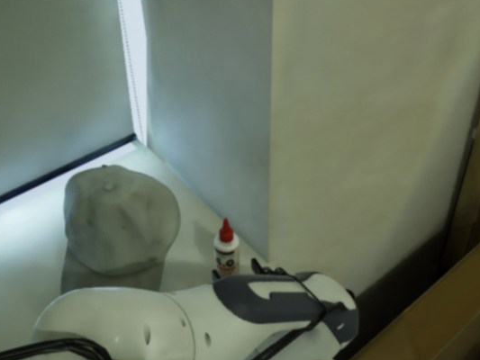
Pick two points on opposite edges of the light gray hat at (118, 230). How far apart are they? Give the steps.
Real size ~ 18.1 cm
Edge pixels: (64, 229), (178, 233)
Size in pixels = sqrt((178 - 64)**2 + (233 - 229)**2) = 114 px
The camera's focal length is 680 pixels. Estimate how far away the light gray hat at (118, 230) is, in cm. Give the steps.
Distance from the camera = focal length * real size / size in pixels = 680 * 18.1 / 114 = 108.0 cm
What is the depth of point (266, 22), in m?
0.91
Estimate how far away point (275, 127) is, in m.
1.02
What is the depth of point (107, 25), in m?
1.24
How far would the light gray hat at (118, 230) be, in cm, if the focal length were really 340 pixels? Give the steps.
Distance from the camera = focal length * real size / size in pixels = 340 * 18.1 / 114 = 54.0 cm
